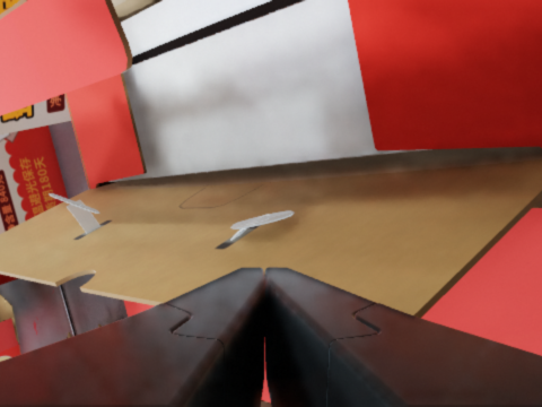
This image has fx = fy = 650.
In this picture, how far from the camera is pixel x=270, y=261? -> 17.3 centimeters.
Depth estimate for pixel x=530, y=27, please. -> 16.7 centimeters.
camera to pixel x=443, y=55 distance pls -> 18.6 centimeters.
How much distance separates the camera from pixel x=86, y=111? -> 35.2 centimeters.
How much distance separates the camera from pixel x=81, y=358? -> 5.4 centimeters.
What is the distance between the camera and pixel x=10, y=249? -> 30.0 centimeters.
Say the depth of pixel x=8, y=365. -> 5.2 centimeters.
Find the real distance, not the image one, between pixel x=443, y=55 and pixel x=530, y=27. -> 2.6 centimeters.
